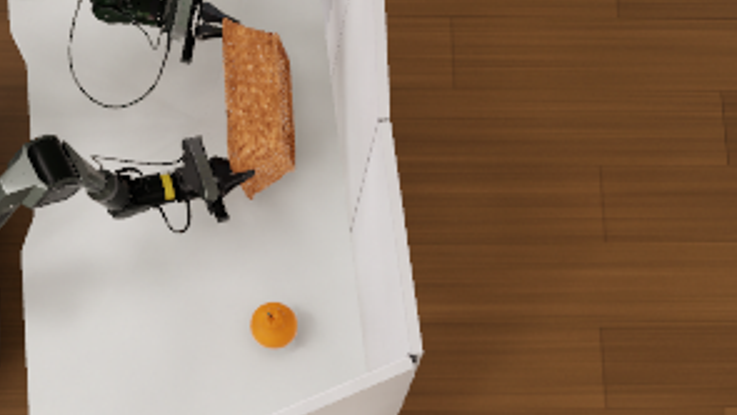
From where the camera is, is point (318, 366) the more distant one compared to point (645, 393)? Answer: No.
How far into the scene is the brown wicker basket at (253, 83), counting from the camera? Report lengths in m. Roughly is fine. Number only. Answer: 3.2
How far away does point (321, 386) sit from the point where this was shot? Report lengths in m. Roughly is fine. Number only. Answer: 3.2
